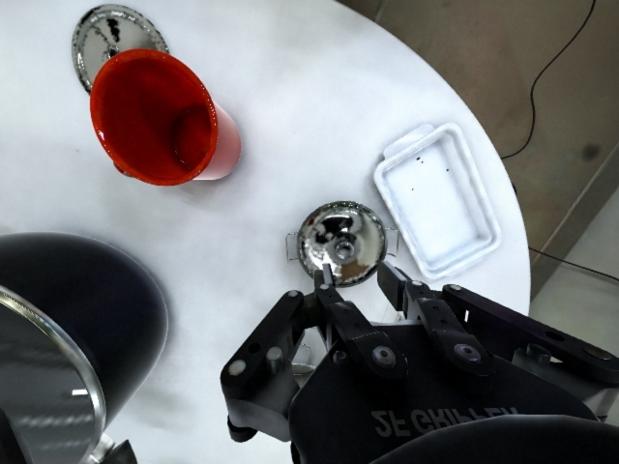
Q1. Range to point (142,194)?
A. 49.1cm
B. 23.9cm
A1. B

Q2. Camera distance of the lid located at (349,229)?
A. 20.7cm
B. 10.9cm
A2. A

Q3. The white rectangular kitchenware located at (430,168) further away than the red mug located at (160,90)?
A. No
B. Yes
A3. B

Q4. Distance of the black cooking pot located at (132,333) from the lens?
A. 20.7cm
B. 11.3cm
C. 37.9cm
D. 6.2cm
A4. A

Q5. I need the actual distance from the red mug located at (160,90) to point (142,194), not the on-screen one.
A. 19.3cm
B. 47.5cm
C. 30.3cm
D. 12.3cm
A5. D

Q6. distance from the white rectangular kitchenware located at (430,168) to the black cooking pot located at (132,333)?
A. 57.7cm
B. 37.4cm
A6. B

